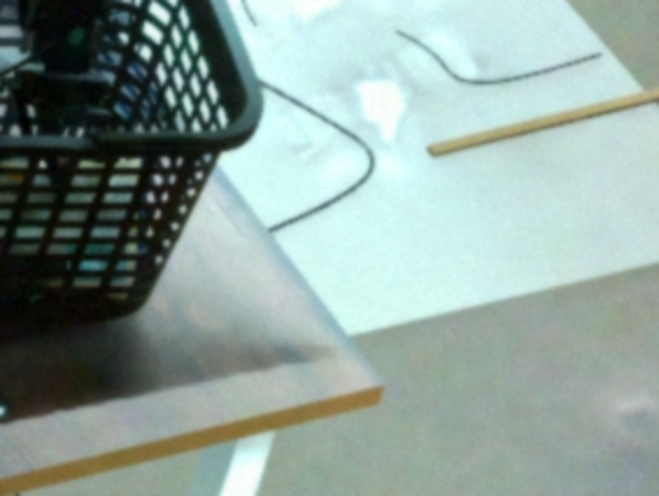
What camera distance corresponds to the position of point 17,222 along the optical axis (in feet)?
14.090

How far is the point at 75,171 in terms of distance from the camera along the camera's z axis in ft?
13.983

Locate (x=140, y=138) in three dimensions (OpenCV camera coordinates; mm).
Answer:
(-166, -96, 4234)

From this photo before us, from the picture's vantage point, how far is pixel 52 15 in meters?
4.268

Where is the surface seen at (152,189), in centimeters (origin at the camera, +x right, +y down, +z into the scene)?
(-15.8, -5.2, 431.0)

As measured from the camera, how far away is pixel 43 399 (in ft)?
14.323

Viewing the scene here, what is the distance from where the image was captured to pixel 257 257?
4.592 m

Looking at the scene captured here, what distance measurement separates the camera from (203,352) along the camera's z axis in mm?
4470

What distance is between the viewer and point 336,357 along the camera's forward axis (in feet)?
14.806

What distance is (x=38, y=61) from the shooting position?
4346 millimetres

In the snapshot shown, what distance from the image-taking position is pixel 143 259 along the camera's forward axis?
4.381m
